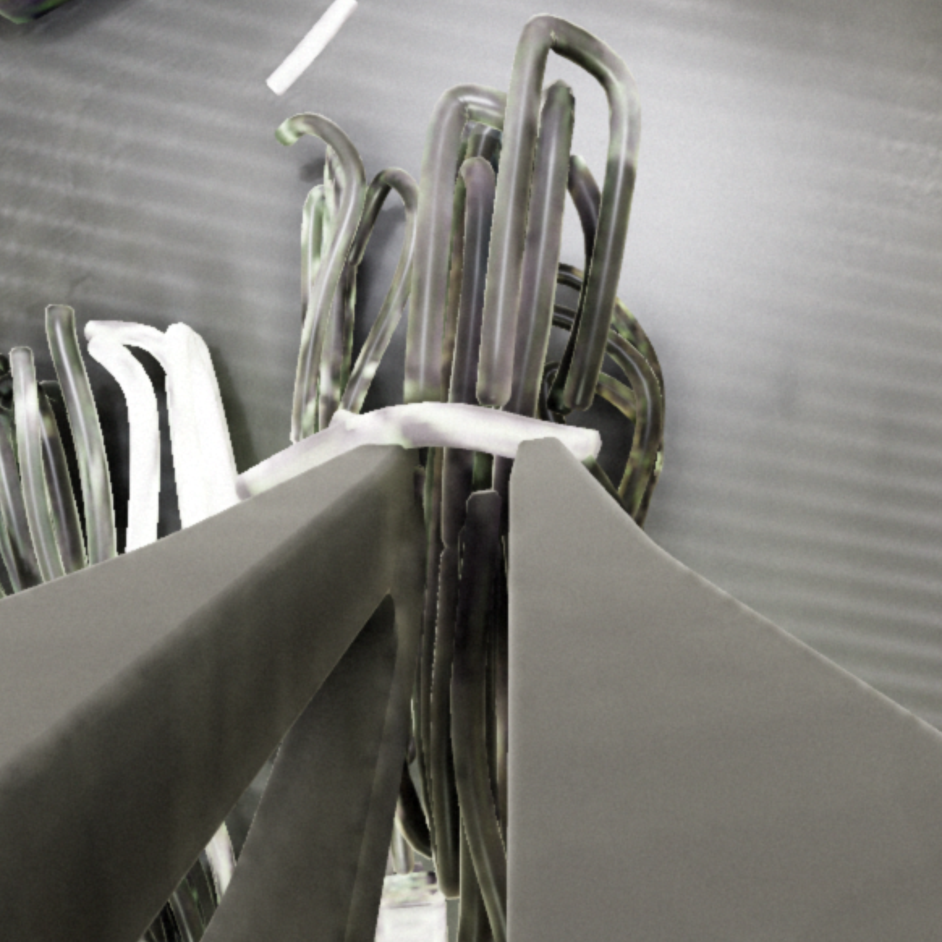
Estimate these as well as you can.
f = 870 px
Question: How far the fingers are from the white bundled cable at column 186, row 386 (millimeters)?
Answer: Around 71mm.

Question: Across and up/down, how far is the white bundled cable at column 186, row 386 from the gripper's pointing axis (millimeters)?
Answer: 48mm left, then 15mm down.

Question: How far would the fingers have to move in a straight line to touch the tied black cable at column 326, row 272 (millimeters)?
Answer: Around 59mm.

